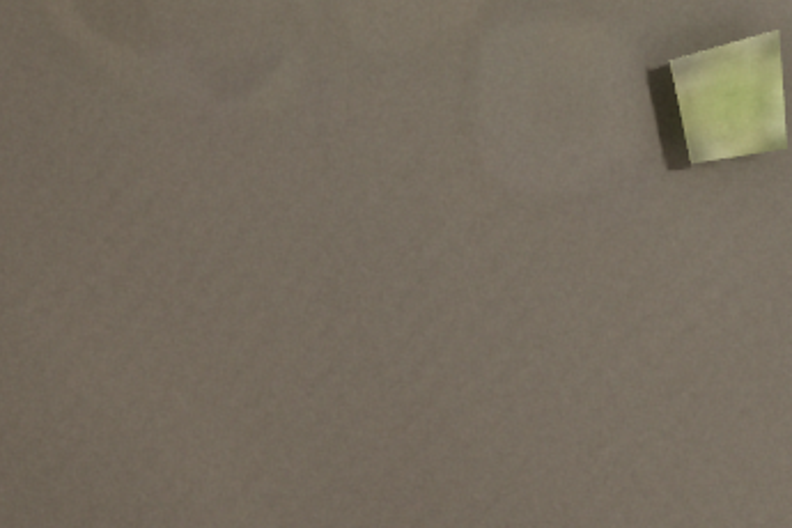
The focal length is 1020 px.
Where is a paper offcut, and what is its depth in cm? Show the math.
Pixel: (708, 88)
Opposite edges: (724, 46), (746, 154)
Apparent size = √((746 - 724)² + (154 - 46)²) = 110 px
Actual size ≈ 1.0 cm
Depth = focal length · actual size / apparent size = 1020 · 1.0 / 110 = 9.3 cm
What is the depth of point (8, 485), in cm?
10.9
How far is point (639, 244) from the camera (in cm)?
10.2
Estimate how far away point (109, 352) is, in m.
0.105
